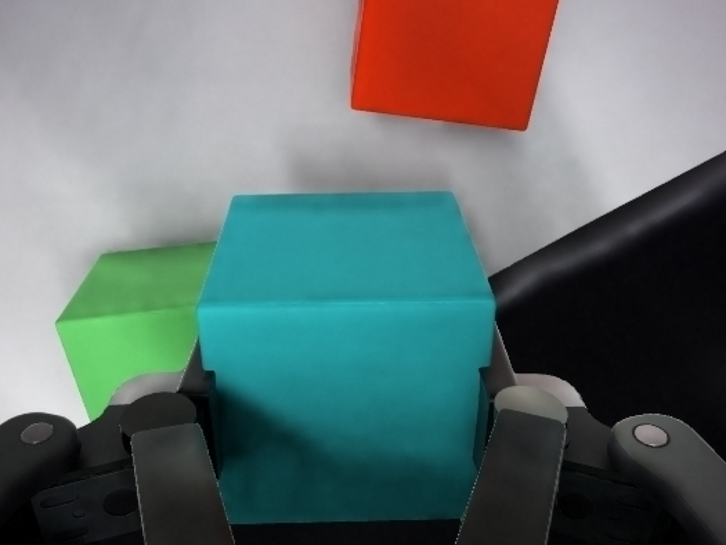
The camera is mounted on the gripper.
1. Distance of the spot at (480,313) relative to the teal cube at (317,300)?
around 2.9 centimetres
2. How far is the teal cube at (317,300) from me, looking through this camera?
around 13.1 centimetres
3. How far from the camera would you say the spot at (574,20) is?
around 25.8 centimetres
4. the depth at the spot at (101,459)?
around 11.9 centimetres
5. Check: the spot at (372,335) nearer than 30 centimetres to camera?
yes
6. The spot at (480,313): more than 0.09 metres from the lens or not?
yes
